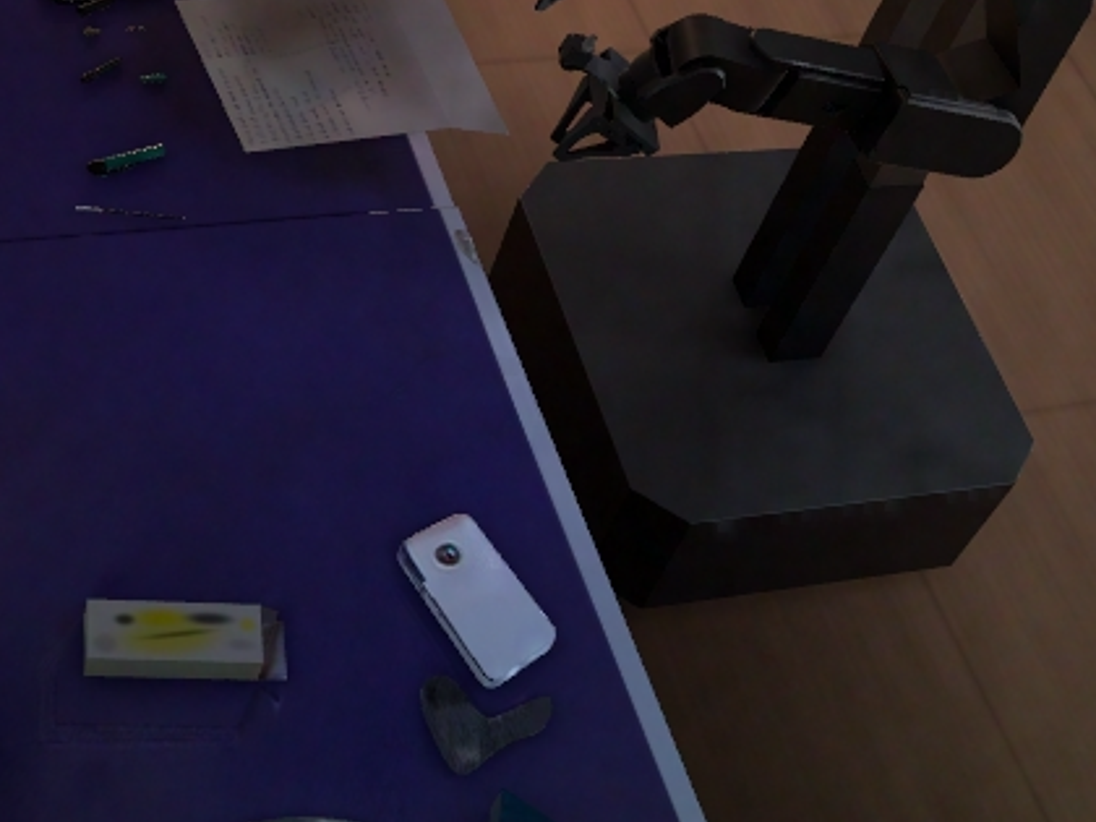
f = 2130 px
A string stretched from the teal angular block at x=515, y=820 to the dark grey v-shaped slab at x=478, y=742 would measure 0.09 metres.
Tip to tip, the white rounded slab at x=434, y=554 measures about 0.15 metres.
